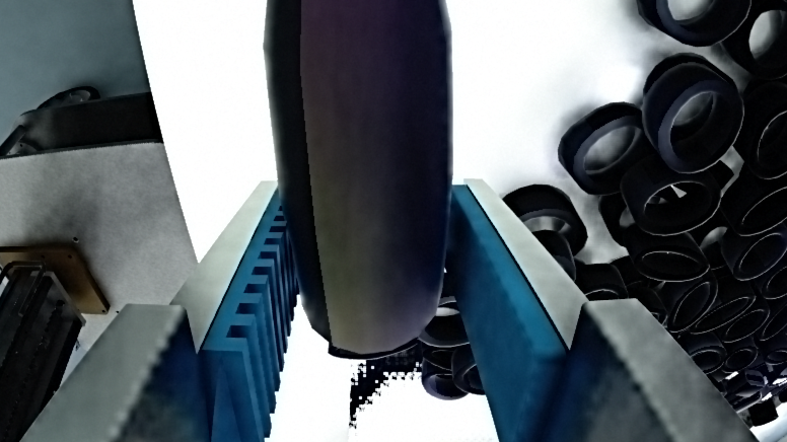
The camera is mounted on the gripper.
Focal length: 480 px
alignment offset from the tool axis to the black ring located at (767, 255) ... Right: 179 mm and down: 37 mm
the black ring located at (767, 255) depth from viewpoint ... 153 mm
